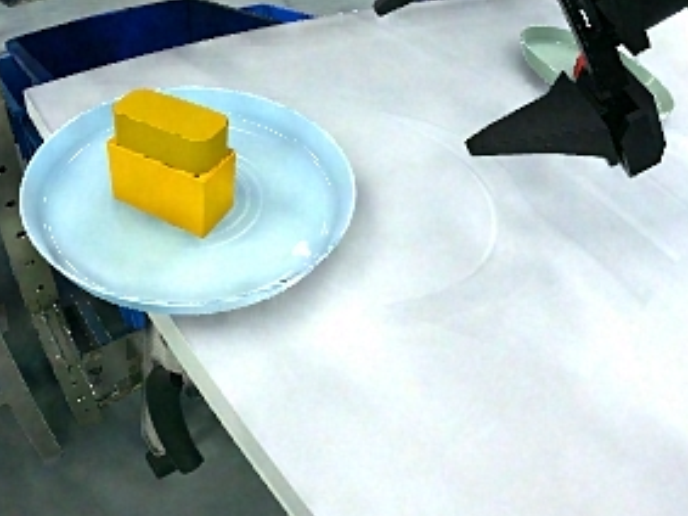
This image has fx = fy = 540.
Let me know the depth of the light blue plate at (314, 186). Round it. 32 cm
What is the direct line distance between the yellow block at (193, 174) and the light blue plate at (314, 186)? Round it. 9 cm
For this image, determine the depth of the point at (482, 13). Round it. 63 cm
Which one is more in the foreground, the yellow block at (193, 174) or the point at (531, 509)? the point at (531, 509)
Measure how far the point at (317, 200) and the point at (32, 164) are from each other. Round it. 16 cm
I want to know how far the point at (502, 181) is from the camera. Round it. 37 cm
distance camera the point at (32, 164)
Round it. 26 cm
